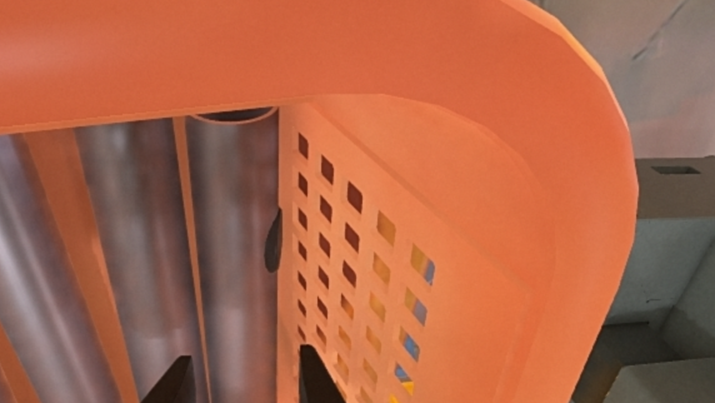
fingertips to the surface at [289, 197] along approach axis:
3 centimeters
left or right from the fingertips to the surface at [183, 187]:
left
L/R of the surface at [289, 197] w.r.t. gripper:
right
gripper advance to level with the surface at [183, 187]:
5 centimeters
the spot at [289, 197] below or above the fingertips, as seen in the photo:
above
